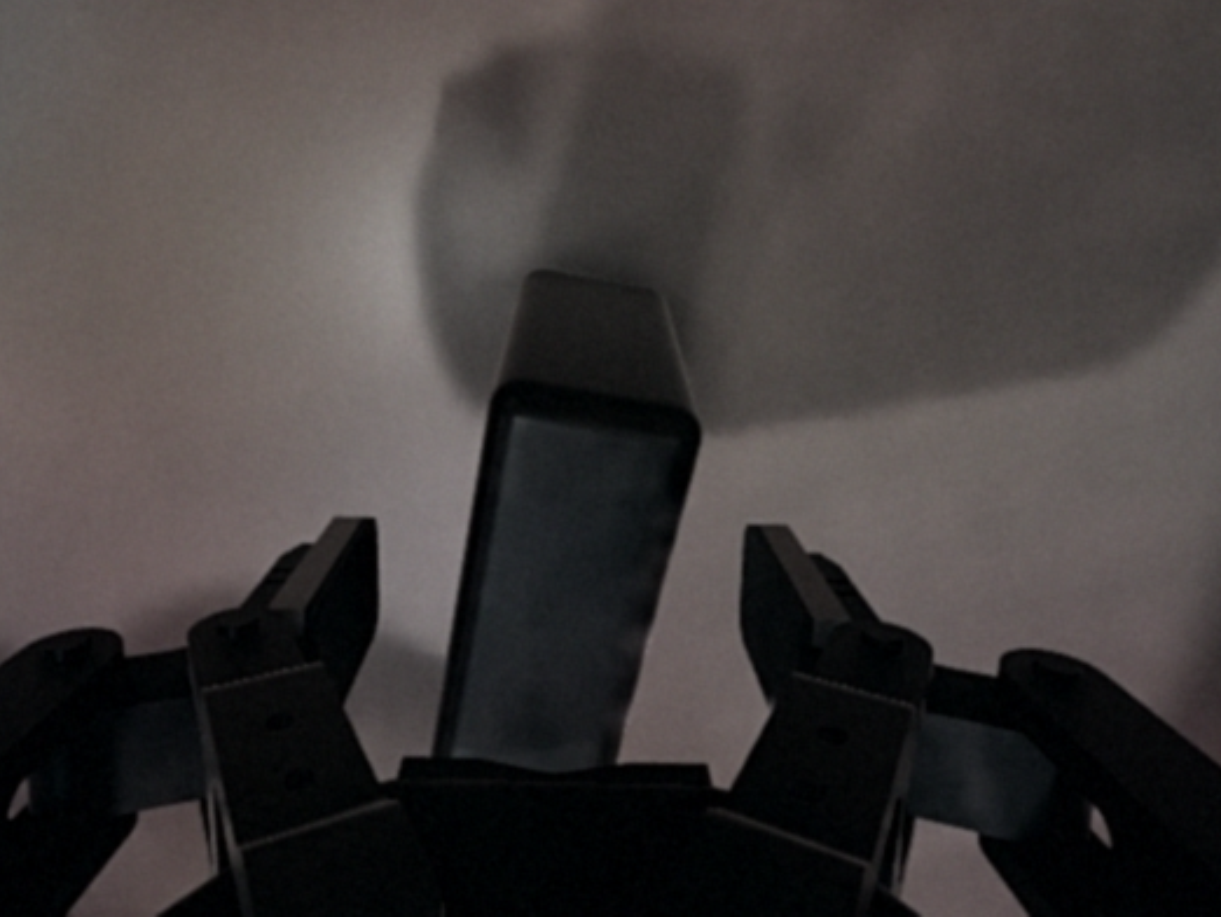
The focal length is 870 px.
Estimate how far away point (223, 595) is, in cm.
27.8
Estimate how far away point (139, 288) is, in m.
0.24
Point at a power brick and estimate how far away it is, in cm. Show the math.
Pixel: (590, 354)
Edge pixels: (470, 509), (675, 543)
Apparent size = √((675 - 470)² + (543 - 509)²) = 208 px
Actual size ≈ 3.9 cm
Depth = focal length × actual size / apparent size = 870 × 3.9 / 208 = 16.3 cm
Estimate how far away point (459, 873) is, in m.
0.07
